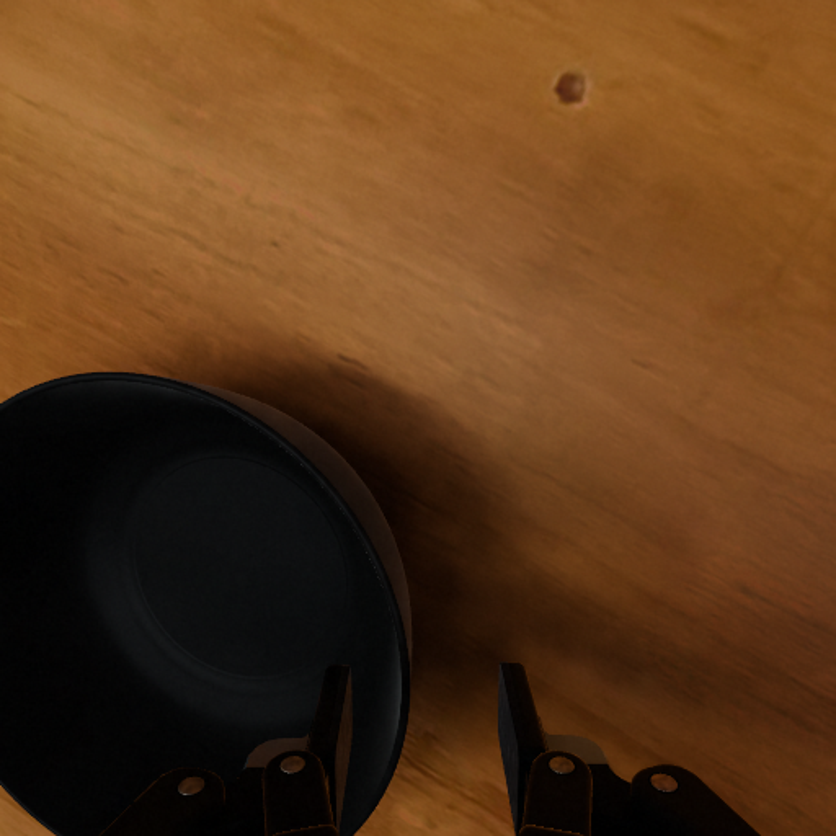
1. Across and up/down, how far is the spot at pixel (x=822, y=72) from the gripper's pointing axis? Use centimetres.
Right by 11 cm, then up by 16 cm
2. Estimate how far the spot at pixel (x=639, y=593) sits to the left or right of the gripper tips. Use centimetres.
Right by 7 cm
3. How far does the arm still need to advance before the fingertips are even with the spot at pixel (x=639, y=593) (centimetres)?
5 cm
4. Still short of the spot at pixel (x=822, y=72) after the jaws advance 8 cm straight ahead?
No
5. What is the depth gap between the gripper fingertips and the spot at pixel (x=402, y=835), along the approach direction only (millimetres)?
76 mm
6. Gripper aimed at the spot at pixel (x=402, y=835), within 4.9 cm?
No
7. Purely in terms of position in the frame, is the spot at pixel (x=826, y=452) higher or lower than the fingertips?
Higher
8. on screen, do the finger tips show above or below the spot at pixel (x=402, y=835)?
Above
